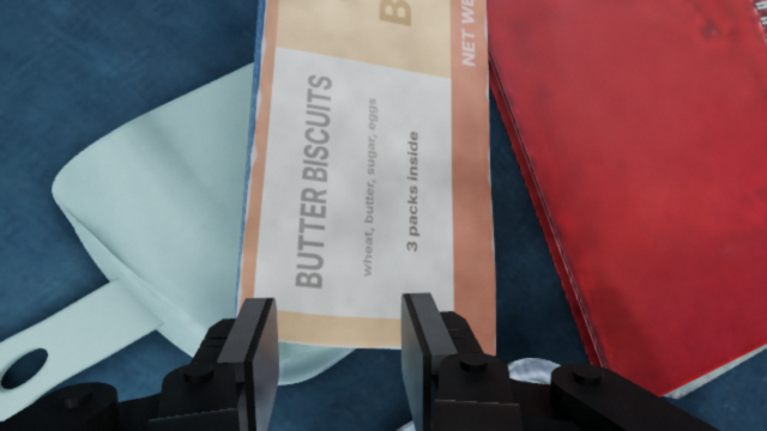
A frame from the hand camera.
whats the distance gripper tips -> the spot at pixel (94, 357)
approx. 5 inches
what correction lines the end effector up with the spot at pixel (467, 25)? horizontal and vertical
right by 2 inches, up by 3 inches
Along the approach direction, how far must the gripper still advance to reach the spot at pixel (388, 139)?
approx. 4 inches
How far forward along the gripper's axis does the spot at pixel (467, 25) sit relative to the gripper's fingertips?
approx. 5 inches
